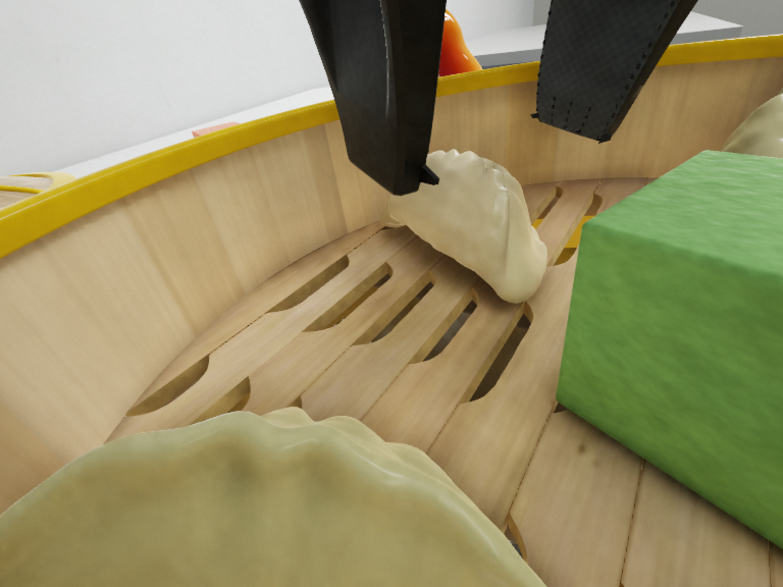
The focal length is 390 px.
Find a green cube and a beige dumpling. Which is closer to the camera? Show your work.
Green cube: at (743, 280), depth ≈ 3.6 cm
Beige dumpling: at (503, 254), depth ≈ 8.6 cm
Comparison: 3.6 < 8.6
Closer to the camera: green cube
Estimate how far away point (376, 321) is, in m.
0.09
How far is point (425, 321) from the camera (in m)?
0.09
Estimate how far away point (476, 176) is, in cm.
9.0
